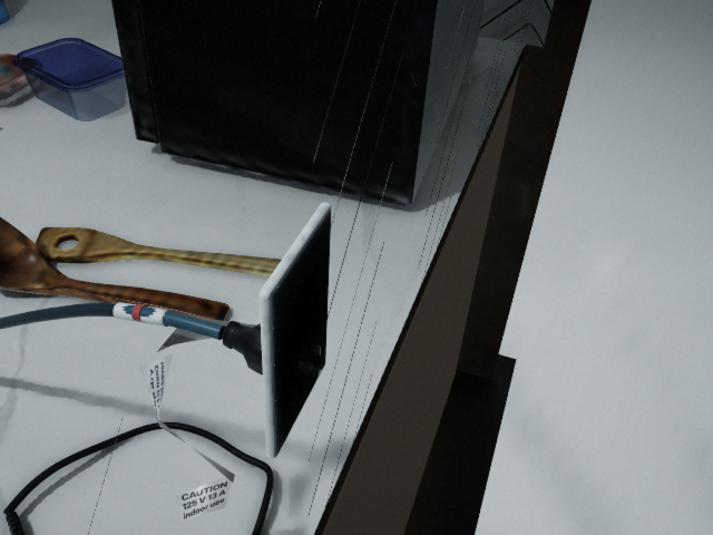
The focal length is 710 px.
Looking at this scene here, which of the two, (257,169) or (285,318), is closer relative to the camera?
(285,318)

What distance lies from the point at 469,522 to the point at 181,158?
105.9 centimetres

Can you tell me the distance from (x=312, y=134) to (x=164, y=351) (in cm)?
31.9

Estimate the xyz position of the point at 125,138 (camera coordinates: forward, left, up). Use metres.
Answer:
(0.984, 0.322, 0.179)

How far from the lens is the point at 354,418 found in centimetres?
63.5

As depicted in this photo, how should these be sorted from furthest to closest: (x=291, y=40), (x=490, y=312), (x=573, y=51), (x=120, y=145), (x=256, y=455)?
1. (x=490, y=312)
2. (x=573, y=51)
3. (x=120, y=145)
4. (x=291, y=40)
5. (x=256, y=455)

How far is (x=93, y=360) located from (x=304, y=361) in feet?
1.217

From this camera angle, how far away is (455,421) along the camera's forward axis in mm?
1778

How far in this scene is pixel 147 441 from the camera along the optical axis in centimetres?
60.4

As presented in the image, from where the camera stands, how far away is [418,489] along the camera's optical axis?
63.91 inches

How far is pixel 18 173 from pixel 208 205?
0.845 feet

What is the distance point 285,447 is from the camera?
1.991 ft

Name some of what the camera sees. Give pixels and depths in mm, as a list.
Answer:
- coffee maker power cord [15,504]: 535 mm
- light wooden slotted spatula [117,250]: 785 mm
- brown wooden ladle [5,243]: 745 mm
- blue-grey cable [134,312]: 417 mm
- socket [289,288]: 329 mm

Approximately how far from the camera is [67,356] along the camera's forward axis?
2.208ft

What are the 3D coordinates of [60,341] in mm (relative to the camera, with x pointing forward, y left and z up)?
(687, 288, -72)

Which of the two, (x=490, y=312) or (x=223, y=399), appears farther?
(x=490, y=312)

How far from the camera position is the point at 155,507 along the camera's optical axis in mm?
557

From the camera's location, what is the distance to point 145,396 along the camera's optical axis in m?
0.641
